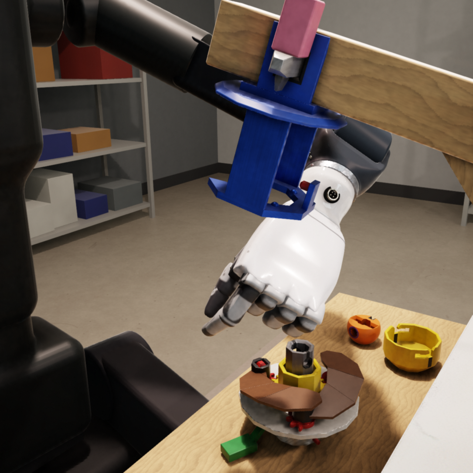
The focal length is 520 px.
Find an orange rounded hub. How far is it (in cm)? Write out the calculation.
Position in the image: (357, 332)
Edges: (347, 329), (380, 329)
Apparent size = 380 - 347 = 33 px
Real size ~ 4.7 cm
Depth = focal length * real size / apparent size = 520 * 4.7 / 33 = 74.1 cm
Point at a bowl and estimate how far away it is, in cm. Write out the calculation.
Position in the image: (414, 357)
Edges: (383, 345), (440, 350)
Apparent size = sqrt((440 - 383)**2 + (350 - 345)**2) = 57 px
Real size ~ 7.1 cm
Depth = focal length * real size / apparent size = 520 * 7.1 / 57 = 64.8 cm
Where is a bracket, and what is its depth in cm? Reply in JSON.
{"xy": [266, 122], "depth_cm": 25.9}
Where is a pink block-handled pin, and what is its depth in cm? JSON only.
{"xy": [290, 27], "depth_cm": 23.8}
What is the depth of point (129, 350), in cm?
91.5
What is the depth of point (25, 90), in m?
0.62
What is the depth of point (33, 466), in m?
0.79
